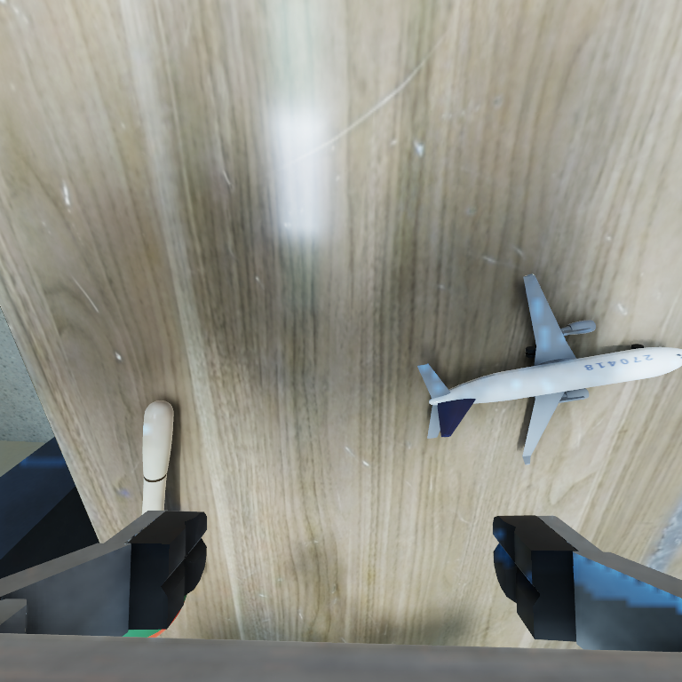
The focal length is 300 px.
> how far forward along the approach axis is the toy plane near x=554, y=377 relative to the finger tips
Roughly is fine.
3in
> Does the TCP fall short of the point at x=609, y=360 after 2in along its heading? (yes/no)
yes
> Distance of the point at x=293, y=508 from the gripper fingertips? Roughly is fine.
7in
> What is the lateral distance, with direction, from the gripper tips to the toy plane near x=554, y=377? Roughly is fine.
right: 4in
> Aligning with the point at x=609, y=360. Lateral correction? Vertical correction? Roughly is fine.
right: 5in / up: 2in
> Before grasping the point at x=561, y=244, does the gripper need to go left? (yes/no)
no
